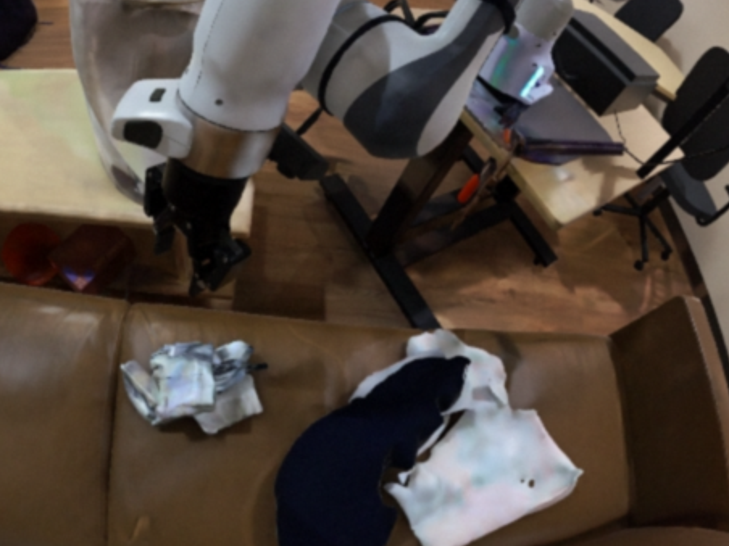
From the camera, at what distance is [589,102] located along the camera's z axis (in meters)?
1.01

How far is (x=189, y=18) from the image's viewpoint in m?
0.58

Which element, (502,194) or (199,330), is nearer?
(199,330)

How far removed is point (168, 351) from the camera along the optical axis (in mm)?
596

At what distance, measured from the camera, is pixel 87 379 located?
585 mm

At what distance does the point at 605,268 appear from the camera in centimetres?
185.1

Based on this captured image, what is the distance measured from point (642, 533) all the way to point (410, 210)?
1002 millimetres

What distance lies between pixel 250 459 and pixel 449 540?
369mm

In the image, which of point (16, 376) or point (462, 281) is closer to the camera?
point (16, 376)

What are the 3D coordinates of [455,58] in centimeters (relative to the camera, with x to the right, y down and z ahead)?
(6.4, -14.8, 26.6)

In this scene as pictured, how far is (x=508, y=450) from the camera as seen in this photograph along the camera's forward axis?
0.73 meters

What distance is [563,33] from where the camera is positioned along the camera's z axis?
975 mm

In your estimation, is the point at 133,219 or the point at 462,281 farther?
the point at 462,281

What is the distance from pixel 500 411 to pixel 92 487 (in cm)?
74.2

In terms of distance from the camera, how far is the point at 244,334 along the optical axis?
0.72 m

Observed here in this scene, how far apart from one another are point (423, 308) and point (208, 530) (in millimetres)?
911

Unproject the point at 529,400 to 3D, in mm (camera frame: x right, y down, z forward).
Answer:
(345, 264, 817)

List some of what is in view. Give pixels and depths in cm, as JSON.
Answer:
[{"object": "dark maroon carton", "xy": [105, 253], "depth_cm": 93.4}, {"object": "dark navy garment", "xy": [345, 532], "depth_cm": 55.7}, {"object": "white garment", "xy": [497, 440], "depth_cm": 74.6}]
